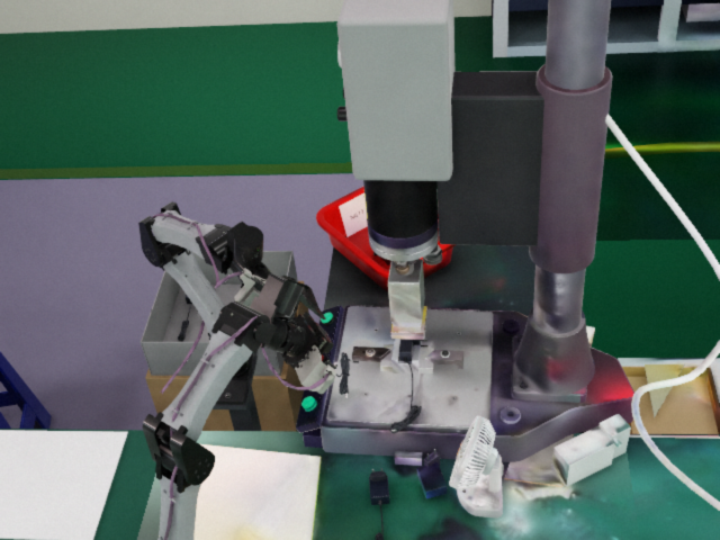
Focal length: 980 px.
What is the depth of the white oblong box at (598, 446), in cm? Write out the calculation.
True span: about 17.9 cm
Endpoints: (553, 471), (631, 429)
Span in pixels = sqrt((631 - 553)^2 + (471 - 429)^2) = 89 px
Depth = focal length * true span / span in pixels = 980 * 17.9 / 89 = 197.1 cm
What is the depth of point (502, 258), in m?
2.544
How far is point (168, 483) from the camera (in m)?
1.689
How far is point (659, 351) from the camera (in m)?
3.259
